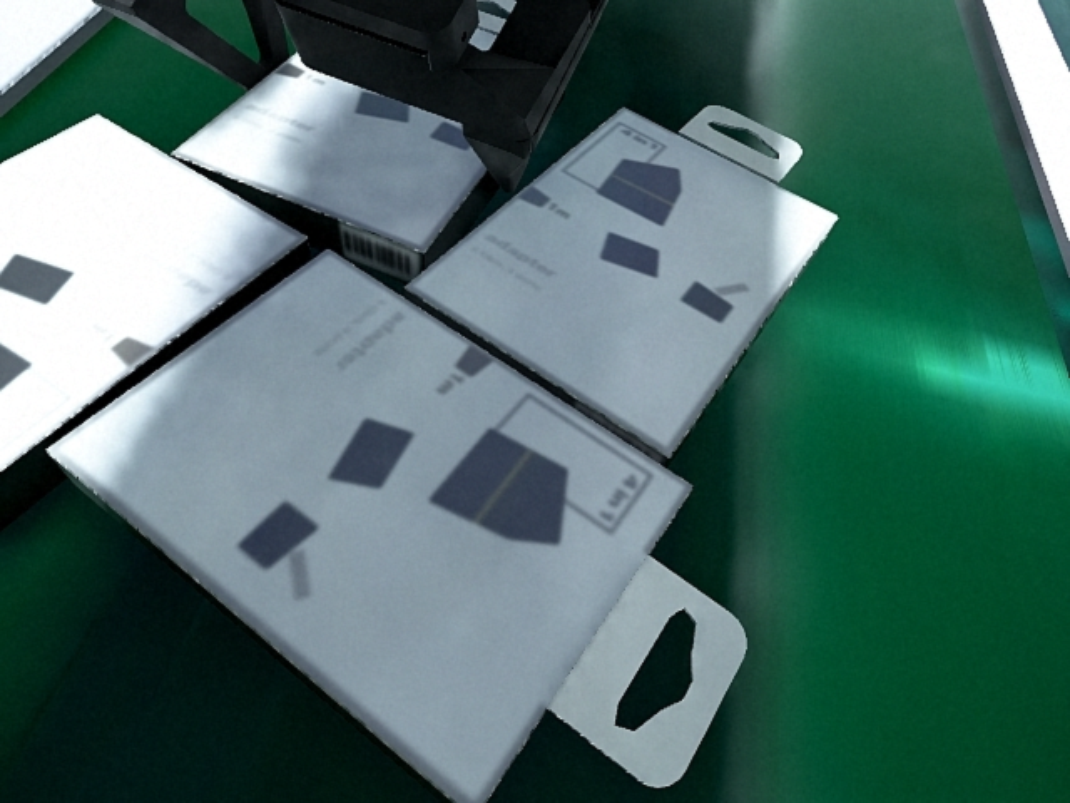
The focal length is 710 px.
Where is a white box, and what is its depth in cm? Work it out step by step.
Pixel: (440, 519)
Endpoints: (209, 334), (693, 754)
Span in pixels = sqrt((693 - 209)^2 + (754 - 334)^2) = 641 px
True span: about 16.1 cm
Depth = focal length * true span / span in pixels = 710 * 16.1 / 641 = 17.8 cm
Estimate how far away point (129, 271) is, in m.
0.206
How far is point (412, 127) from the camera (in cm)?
26.0
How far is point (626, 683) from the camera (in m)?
0.156
